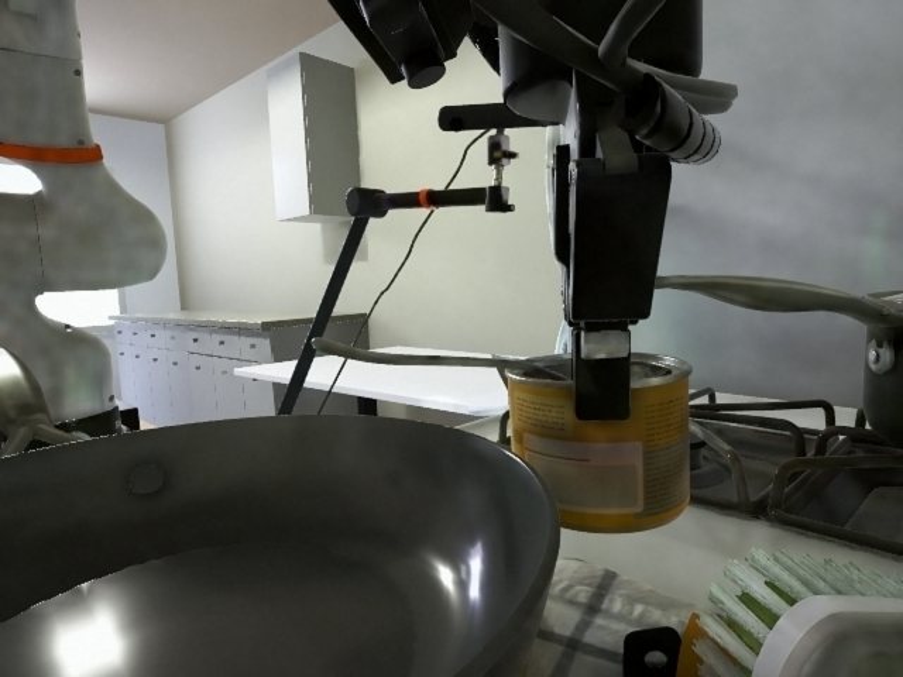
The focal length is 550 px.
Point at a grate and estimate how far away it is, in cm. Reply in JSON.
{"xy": [820, 460], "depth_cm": 32.8}
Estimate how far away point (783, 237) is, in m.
0.59
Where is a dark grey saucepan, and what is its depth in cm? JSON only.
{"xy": [797, 298], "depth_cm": 27.8}
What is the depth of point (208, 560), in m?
0.20
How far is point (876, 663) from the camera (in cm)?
9.1
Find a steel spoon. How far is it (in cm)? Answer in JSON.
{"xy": [335, 349], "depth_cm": 22.0}
